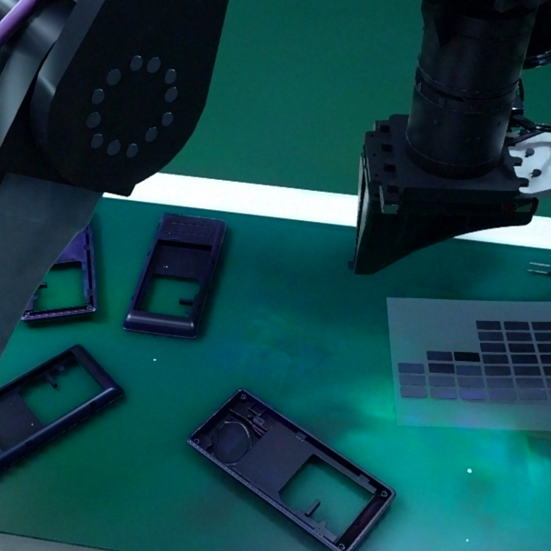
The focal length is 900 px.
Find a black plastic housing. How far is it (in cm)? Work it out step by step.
Location: (231, 429)
Endpoints: (214, 411), (371, 527)
Size in the image = √((371 - 214)² + (527 - 411)²) = 195 px
Actual size ≈ 12.5 cm
Depth = focal length · actual size / size in the image = 900 · 12.5 / 195 = 57.7 cm
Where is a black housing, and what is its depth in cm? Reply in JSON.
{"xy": [5, 443], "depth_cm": 57.5}
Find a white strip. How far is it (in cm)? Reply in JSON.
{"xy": [315, 203], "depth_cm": 76.0}
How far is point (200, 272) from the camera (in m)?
0.691
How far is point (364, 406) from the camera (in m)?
0.605
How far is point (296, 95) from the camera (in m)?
0.884
